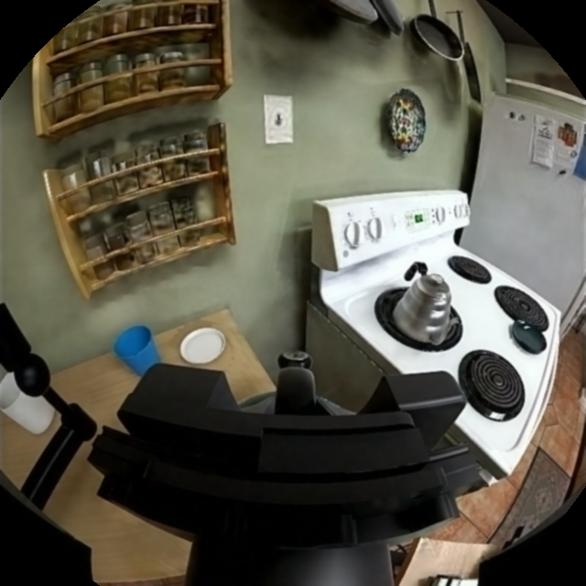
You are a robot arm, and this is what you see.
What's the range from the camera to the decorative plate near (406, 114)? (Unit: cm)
55.7 cm, roughly.
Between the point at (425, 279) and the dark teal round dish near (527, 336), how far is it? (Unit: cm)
Roughly 41.1 cm in a straight line.
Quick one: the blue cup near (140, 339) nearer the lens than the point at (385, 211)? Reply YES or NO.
YES
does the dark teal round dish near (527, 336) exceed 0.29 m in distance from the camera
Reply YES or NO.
YES
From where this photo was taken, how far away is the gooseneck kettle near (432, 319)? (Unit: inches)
The depth is 17.4 in.
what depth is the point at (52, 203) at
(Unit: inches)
Roughly 8.4 in from the viewpoint.
